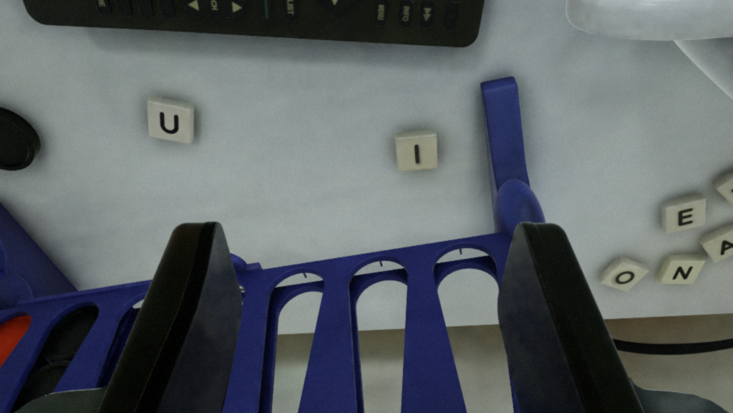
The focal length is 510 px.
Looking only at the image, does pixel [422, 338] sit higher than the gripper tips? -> No.
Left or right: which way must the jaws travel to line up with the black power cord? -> Right.
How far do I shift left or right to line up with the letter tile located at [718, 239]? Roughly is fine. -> 19 cm right.
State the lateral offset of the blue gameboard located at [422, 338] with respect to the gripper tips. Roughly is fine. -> 2 cm right.
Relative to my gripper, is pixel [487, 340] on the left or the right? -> Right.
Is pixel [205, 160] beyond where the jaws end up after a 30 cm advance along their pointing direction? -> No.
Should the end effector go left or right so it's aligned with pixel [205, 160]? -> Left.
